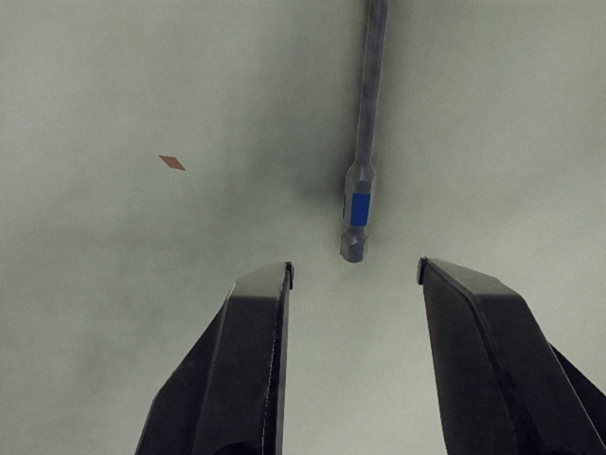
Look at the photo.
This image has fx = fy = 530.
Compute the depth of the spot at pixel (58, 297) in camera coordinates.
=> Estimated at 15.0 cm.
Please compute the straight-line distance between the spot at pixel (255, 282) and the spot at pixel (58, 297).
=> Straight line: 9.1 cm.
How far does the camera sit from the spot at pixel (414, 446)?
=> Around 21.8 cm.
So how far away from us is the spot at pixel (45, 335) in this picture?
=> The camera is 16.1 cm from the spot at pixel (45, 335).
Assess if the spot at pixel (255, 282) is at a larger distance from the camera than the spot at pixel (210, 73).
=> no
